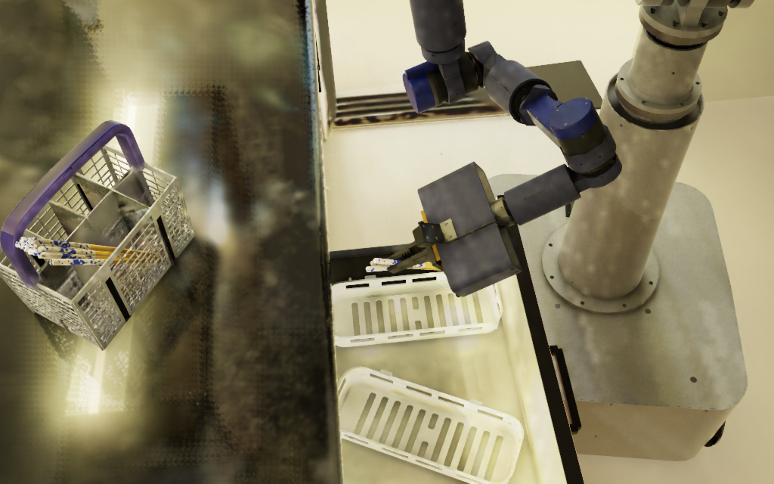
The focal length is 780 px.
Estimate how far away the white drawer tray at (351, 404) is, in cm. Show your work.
True size ≈ 10.8 cm
Edges: (413, 463), (438, 391)
Size in the image = √((438 − 413)² + (463 − 391)²) = 76 px
Depth = focal length × true size ÷ size in the image = 780 × 10.8 ÷ 76 = 110.8 cm
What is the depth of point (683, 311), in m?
1.634
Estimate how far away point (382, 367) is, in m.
1.205
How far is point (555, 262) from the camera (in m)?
1.707
